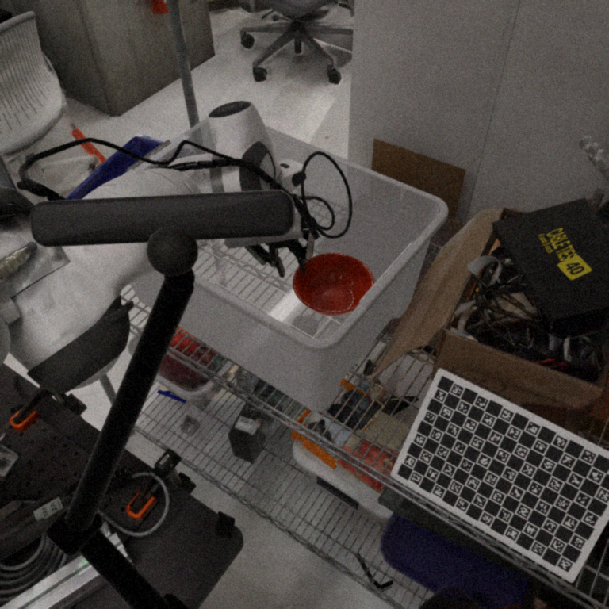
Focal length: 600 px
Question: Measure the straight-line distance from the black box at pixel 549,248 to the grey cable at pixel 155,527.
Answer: Approx. 73.1 cm

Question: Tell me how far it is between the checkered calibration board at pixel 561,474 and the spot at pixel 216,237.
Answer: Approx. 69.4 cm

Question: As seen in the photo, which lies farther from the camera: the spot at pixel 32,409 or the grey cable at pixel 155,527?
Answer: The spot at pixel 32,409

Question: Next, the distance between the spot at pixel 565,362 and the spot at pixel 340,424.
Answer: Approx. 37.9 cm

